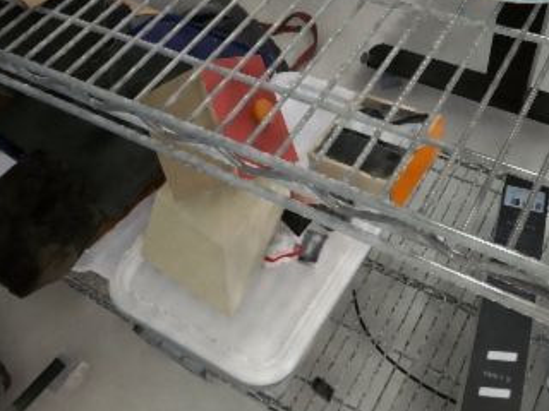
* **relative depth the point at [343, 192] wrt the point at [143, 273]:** -498 millimeters
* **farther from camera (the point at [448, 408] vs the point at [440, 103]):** The point at [448, 408]
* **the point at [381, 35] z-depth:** 1421 millimeters
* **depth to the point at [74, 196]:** 728 millimeters
